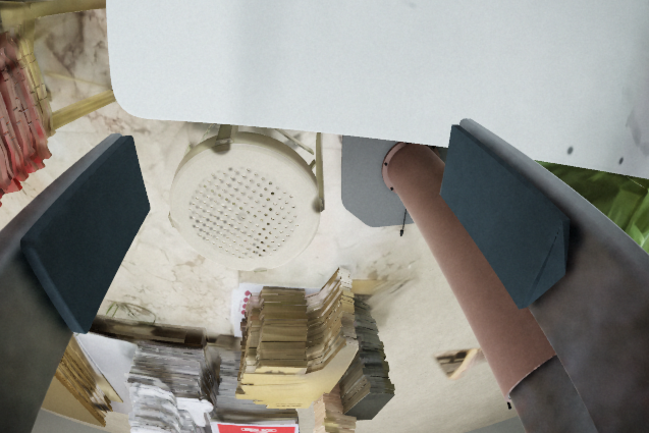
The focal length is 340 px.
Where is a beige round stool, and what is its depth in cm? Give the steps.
Position in the image: (289, 175)
Opposite edges: (170, 191), (324, 205)
Span in the image = sqrt((324 - 170)**2 + (205 - 191)**2) = 155 px
Real span ~ 30.5 cm
Distance from the camera = focal length * real span / span in the image = 340 * 30.5 / 155 = 66.9 cm
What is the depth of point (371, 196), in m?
1.121
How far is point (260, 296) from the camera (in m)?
1.298
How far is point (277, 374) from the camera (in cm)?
103.2
